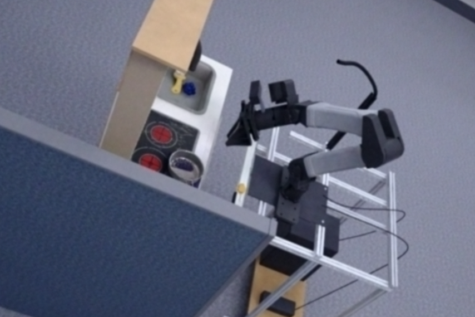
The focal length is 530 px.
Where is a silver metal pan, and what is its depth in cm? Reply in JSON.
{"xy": [198, 174], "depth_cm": 145.0}
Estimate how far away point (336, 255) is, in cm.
241.4
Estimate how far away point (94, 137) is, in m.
2.202
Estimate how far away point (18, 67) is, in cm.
223.2
